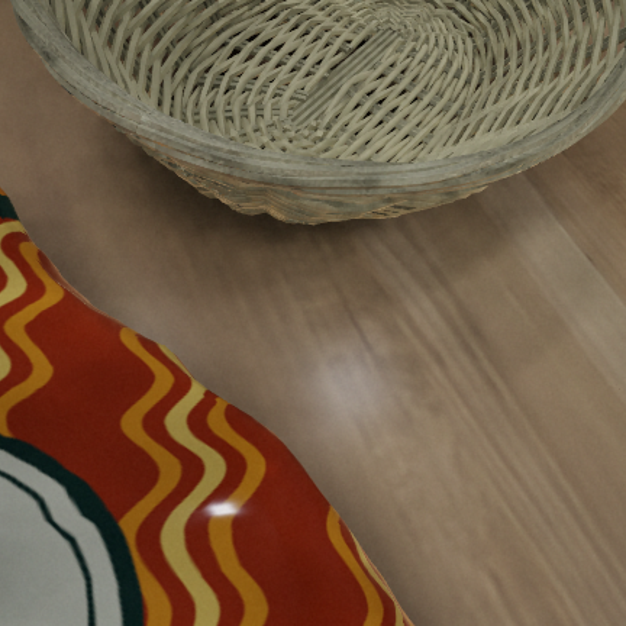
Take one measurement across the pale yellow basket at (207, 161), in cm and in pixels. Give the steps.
Real size: about 11.7 cm
Edge pixels: (93, 112), (614, 112)
Apparent size = 614 - 93 = 521 px
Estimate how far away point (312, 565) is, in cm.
8.3
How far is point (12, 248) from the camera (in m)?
0.107
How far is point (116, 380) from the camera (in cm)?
9.5
